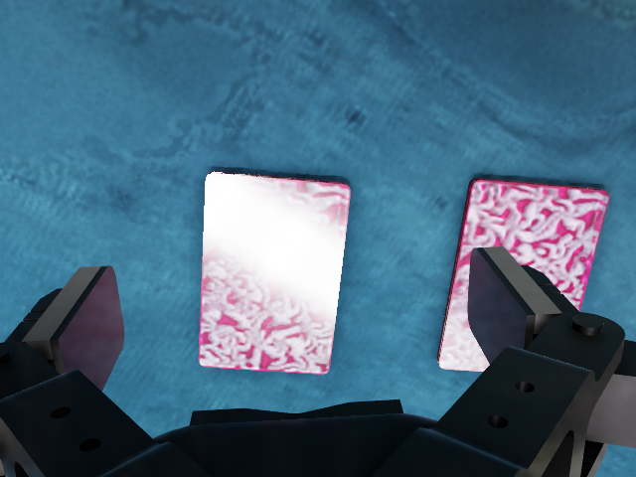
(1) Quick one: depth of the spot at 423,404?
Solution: I'd estimate 293 mm.
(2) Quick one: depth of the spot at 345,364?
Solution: I'd estimate 284 mm.
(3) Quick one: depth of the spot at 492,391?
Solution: I'd estimate 82 mm.
